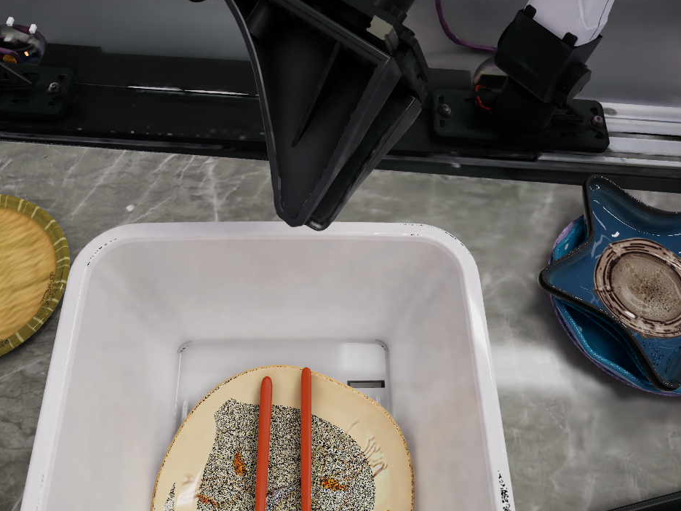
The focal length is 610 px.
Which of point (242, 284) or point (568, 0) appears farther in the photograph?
point (568, 0)

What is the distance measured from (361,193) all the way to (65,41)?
0.411 metres

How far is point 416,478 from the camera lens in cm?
47.2

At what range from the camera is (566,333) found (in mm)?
593

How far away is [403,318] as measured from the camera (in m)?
0.523

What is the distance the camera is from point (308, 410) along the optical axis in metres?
0.490

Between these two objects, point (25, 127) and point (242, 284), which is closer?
point (242, 284)

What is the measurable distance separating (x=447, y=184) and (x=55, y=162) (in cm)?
42.6

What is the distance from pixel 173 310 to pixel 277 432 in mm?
134

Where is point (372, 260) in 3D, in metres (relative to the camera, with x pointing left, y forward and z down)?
(-0.024, 0.460, 0.004)

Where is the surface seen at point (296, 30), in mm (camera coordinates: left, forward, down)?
(19, 267, -99)

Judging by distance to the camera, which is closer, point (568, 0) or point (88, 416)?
point (88, 416)

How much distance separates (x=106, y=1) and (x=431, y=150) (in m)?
0.453

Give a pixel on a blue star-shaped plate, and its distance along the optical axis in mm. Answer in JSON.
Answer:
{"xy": [628, 263], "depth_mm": 599}

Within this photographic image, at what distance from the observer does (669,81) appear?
755 millimetres

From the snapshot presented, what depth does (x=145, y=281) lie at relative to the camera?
1.530 ft

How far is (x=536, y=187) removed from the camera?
2.208 feet

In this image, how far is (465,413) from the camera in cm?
40.3
